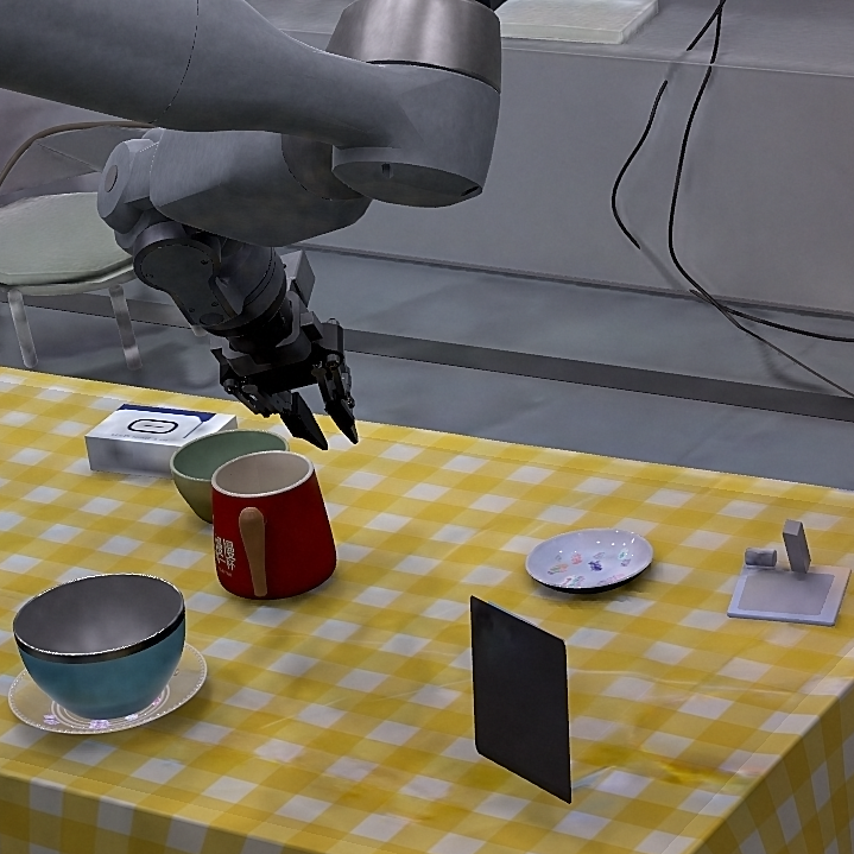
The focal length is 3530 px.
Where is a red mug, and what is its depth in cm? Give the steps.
Position in the image: (254, 550)
Endpoints: (260, 451), (281, 598)
Size in pixels = √((281 - 260)² + (598 - 451)²) = 148 px
True size ≈ 11.7 cm
Distance = focal length · true size / size in pixels = 3530 · 11.7 / 148 = 279.1 cm
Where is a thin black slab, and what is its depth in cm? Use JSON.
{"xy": [536, 748], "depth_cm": 224.5}
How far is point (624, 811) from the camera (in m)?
2.280
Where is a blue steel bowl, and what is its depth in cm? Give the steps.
Position in the image: (69, 634)
Endpoints: (17, 646), (183, 646)
Size in pixels = 183 - 17 = 166 px
True size ≈ 11.6 cm
Distance = focal length · true size / size in pixels = 3530 · 11.6 / 166 = 246.7 cm
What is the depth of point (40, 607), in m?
2.536
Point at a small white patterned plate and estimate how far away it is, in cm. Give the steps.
Position in the image: (590, 550)
Endpoints: (525, 561), (651, 561)
Size in pixels = 651 - 525 = 126 px
True size ≈ 9.4 cm
Distance = focal length · true size / size in pixels = 3530 · 9.4 / 126 = 263.3 cm
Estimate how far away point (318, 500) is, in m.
2.618
